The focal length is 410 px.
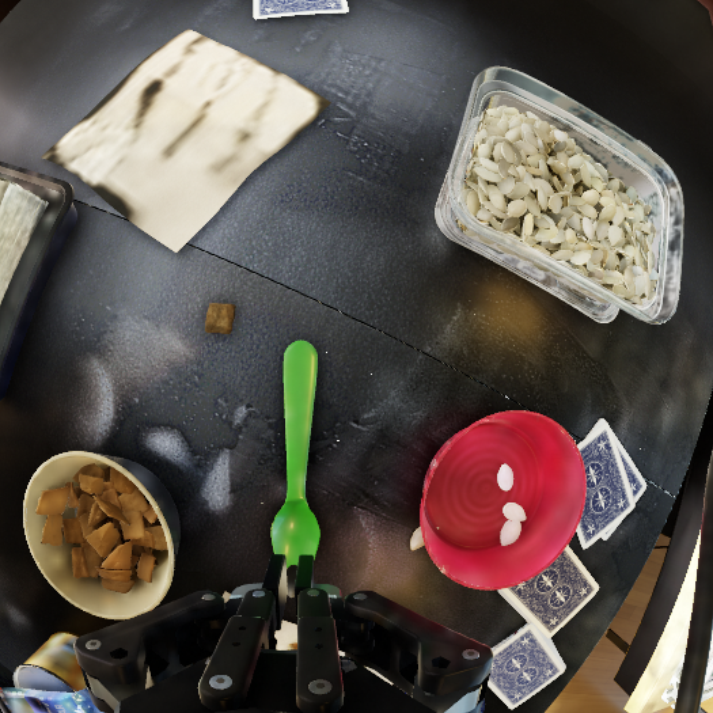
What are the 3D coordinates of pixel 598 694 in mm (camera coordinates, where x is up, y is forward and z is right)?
(-1277, 1025, 1001)

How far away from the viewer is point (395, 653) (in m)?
0.110

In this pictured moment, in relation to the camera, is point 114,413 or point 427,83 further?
point 427,83

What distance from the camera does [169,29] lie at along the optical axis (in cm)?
28.3

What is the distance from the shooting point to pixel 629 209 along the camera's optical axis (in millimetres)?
267

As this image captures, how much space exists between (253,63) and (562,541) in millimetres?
440

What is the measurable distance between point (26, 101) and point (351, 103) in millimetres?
335

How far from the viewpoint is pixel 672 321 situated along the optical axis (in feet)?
0.994

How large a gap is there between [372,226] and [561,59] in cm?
29.9

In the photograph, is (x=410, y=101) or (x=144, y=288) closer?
(x=144, y=288)

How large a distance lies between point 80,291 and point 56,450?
0.127 meters

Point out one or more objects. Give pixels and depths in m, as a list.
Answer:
- black tray [55,236]: 0.234 m
- cream square sheet [236,106]: 0.278 m
- red bowl [450,482]: 0.274 m

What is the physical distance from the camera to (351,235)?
28.2 centimetres

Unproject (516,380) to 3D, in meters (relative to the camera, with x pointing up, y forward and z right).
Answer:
(-0.016, 0.285, 0.117)

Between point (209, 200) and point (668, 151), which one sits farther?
point (668, 151)

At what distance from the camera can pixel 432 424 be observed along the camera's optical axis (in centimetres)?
27.8

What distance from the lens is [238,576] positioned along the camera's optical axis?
0.260 meters

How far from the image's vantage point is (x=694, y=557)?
0.334m
